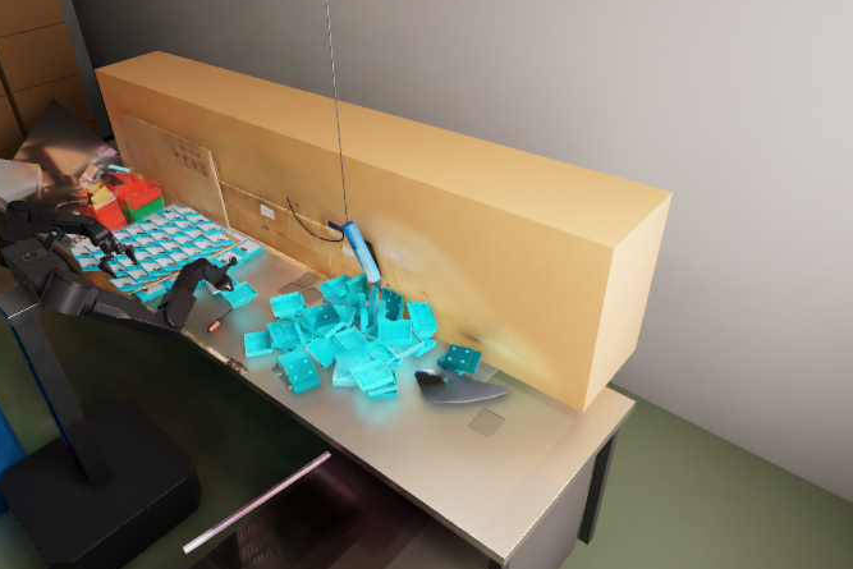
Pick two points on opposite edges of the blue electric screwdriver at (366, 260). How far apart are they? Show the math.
True size ≈ 30.9 cm
Opposite edges: (346, 221), (382, 292)
Size in the image = √((382 - 346)² + (292 - 221)²) = 80 px
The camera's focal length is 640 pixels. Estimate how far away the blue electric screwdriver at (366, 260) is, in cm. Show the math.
Depth = focal length · true size / size in the image = 640 · 30.9 / 80 = 247.2 cm
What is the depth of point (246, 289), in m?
2.60
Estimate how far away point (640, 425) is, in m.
2.90
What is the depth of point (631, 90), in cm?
240.6
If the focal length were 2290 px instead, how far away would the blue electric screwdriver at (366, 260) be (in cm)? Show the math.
Depth = focal length · true size / size in the image = 2290 · 30.9 / 80 = 884.5 cm
